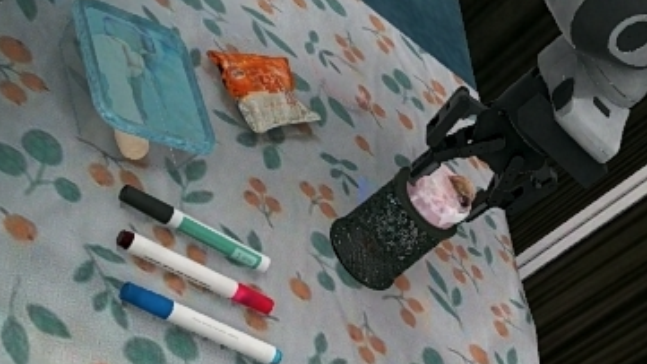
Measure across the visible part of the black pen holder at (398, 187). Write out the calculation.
Actual size ≈ 7.9 cm
Edge pixels: (364, 201), (414, 263)
Size in the image = √((414 - 364)² + (263 - 201)²) = 80 px
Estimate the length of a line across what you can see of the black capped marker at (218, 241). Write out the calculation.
Actual size ≈ 9.8 cm
Edge pixels: (172, 217), (268, 267)
Size in the image = √((268 - 172)² + (267 - 217)²) = 108 px
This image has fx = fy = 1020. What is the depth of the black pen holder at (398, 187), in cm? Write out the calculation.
Distance = focal length × actual size / size in the image = 1020 × 7.9 / 80 = 100.7 cm
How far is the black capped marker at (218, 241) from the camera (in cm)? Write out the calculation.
Distance = focal length × actual size / size in the image = 1020 × 9.8 / 108 = 92.6 cm
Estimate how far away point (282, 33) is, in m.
1.177
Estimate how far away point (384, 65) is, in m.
1.338
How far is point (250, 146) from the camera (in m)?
1.008
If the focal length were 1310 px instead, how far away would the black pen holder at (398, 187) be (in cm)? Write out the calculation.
Distance = focal length × actual size / size in the image = 1310 × 7.9 / 80 = 129.4 cm
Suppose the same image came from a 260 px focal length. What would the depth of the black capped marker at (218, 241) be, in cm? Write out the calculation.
Distance = focal length × actual size / size in the image = 260 × 9.8 / 108 = 23.6 cm
